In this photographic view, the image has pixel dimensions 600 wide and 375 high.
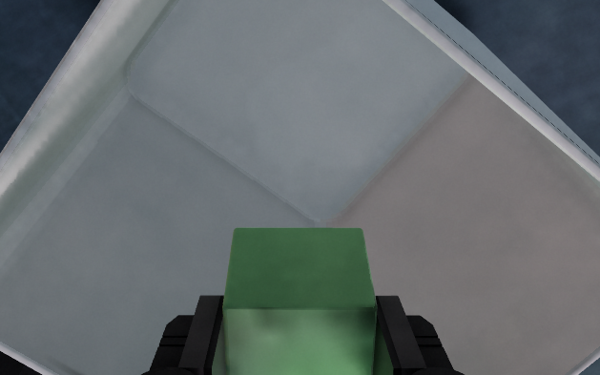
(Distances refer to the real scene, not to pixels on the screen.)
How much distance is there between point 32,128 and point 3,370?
448mm

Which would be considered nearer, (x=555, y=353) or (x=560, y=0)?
(x=555, y=353)

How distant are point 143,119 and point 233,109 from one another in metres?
0.040

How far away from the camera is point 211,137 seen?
307 mm

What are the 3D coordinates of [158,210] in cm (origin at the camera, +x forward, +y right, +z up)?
(24.4, -5.0, -0.8)

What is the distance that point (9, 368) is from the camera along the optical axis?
52.2 cm

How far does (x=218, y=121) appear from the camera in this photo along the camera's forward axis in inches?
12.04

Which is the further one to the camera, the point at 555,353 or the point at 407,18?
the point at 555,353

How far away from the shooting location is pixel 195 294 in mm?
223

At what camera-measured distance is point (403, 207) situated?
279 millimetres

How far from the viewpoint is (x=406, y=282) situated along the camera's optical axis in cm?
24.6

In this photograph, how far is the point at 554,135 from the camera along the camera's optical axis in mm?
137

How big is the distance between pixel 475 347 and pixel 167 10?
0.579ft

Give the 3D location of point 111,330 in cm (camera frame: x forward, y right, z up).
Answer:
(18.7, -5.1, -3.9)

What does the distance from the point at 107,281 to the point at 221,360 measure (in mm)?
60

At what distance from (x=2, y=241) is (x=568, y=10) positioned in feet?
0.765

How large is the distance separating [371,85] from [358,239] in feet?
0.427

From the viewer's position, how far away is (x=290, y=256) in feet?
0.571

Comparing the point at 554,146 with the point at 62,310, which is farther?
the point at 554,146

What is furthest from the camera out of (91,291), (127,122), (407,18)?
(127,122)

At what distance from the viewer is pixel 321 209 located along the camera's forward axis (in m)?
0.324

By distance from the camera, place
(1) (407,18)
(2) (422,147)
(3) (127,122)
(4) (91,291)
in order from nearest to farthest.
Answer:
1. (1) (407,18)
2. (4) (91,291)
3. (3) (127,122)
4. (2) (422,147)

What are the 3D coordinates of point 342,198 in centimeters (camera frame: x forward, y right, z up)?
(32.2, 2.0, -0.5)
